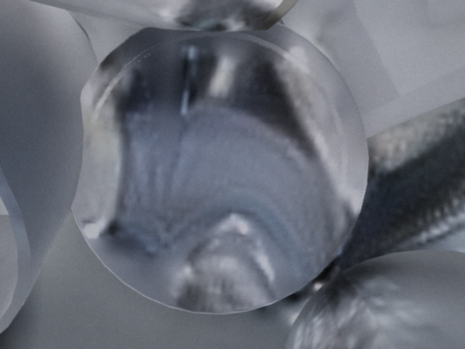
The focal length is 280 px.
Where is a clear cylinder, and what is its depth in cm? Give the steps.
Pixel: (255, 144)
Edge pixels: (79, 174), (367, 164)
Size in the image = √((367 - 79)² + (174 - 164)²) = 288 px
Physical size ≈ 7.4 cm
Depth = focal length · physical size / size in the image = 280 · 7.4 / 288 = 7.2 cm
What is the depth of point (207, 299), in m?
0.07
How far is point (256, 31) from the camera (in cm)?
7.0
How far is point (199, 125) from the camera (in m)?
0.07
